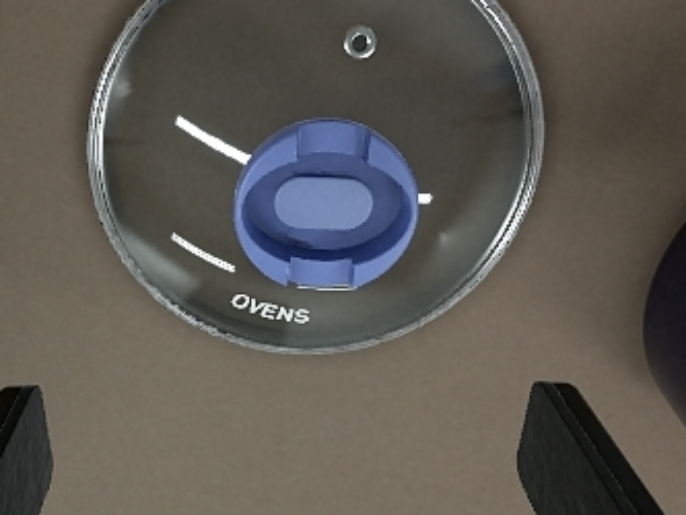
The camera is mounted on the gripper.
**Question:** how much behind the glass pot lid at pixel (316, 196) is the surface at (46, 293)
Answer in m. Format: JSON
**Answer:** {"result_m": 0.049}

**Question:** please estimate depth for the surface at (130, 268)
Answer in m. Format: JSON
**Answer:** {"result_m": 0.245}

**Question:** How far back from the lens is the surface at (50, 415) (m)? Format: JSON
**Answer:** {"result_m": 0.285}

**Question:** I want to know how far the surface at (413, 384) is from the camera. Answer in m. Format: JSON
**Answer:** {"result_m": 0.301}

